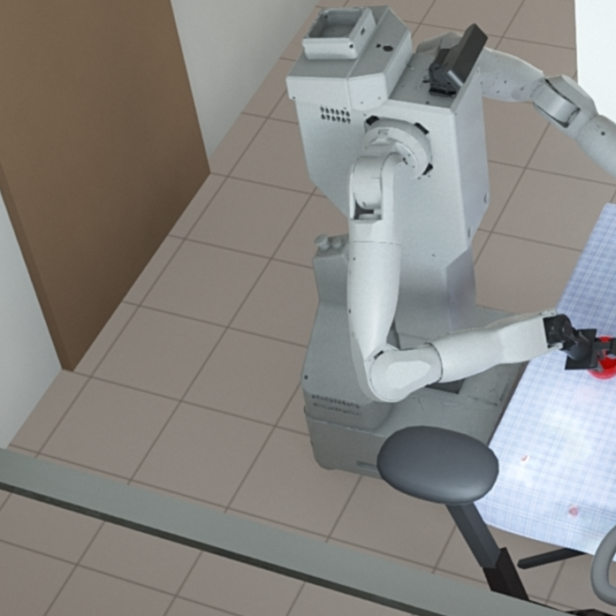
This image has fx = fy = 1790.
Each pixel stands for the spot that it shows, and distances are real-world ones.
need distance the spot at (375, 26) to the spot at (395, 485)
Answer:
1.03 m
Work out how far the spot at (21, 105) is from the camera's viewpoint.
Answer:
4.67 m
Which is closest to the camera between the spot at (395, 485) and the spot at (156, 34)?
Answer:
The spot at (395, 485)
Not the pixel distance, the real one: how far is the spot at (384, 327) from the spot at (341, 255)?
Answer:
0.59 m
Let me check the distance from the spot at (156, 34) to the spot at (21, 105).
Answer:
0.70 m
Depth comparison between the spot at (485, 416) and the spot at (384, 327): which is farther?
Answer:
The spot at (485, 416)
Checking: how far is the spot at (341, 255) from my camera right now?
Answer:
4.44 m
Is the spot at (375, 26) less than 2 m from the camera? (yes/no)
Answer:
No
